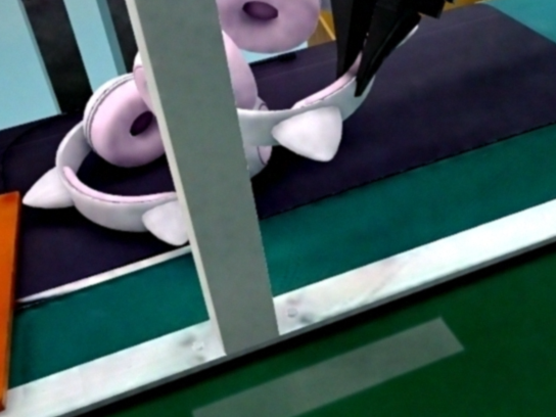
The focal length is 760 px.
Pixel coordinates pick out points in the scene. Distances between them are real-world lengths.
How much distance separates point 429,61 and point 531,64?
0.114 metres

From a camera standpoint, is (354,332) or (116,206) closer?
(354,332)

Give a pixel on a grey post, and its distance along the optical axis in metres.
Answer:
(210,157), 0.454 metres

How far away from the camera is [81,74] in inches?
38.12

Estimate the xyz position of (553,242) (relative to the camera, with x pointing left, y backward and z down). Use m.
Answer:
(-0.224, -0.606, 0.028)

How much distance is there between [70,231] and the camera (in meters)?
0.694

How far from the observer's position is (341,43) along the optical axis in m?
0.562

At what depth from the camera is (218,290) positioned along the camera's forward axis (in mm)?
513

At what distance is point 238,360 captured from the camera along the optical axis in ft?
1.808

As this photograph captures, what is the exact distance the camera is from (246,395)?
1.721ft

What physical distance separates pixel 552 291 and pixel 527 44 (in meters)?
0.409

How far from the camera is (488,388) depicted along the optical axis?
1.641ft

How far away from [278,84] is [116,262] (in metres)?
0.320

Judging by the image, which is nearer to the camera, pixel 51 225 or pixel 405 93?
pixel 51 225

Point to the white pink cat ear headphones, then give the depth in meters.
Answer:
[123, 106], 0.715 meters

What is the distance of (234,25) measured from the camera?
0.656 m

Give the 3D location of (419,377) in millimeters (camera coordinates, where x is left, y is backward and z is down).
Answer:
(-97, -516, 116)

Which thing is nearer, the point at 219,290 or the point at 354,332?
the point at 219,290

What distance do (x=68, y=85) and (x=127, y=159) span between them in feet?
0.906
